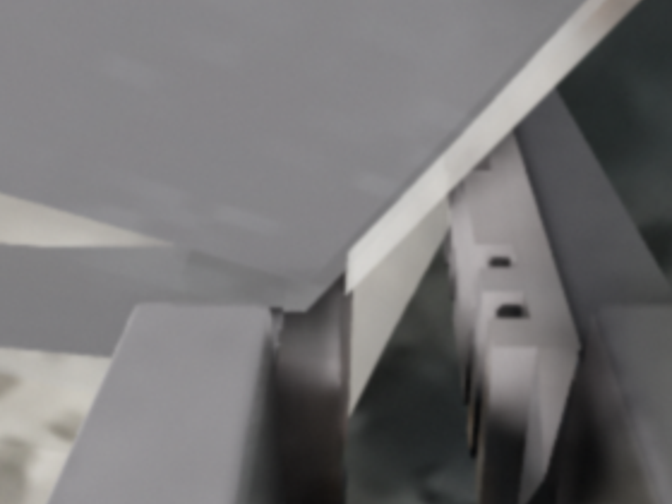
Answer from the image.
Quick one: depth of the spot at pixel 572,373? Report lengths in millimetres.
About 39 mm
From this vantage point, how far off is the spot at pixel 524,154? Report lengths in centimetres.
About 5.4 cm
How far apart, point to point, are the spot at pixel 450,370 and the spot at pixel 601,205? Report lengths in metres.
About 0.087 m
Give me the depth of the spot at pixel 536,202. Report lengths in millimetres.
About 49 mm
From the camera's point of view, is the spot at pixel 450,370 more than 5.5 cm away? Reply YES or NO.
YES
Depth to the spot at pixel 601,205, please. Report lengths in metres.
About 0.049 m
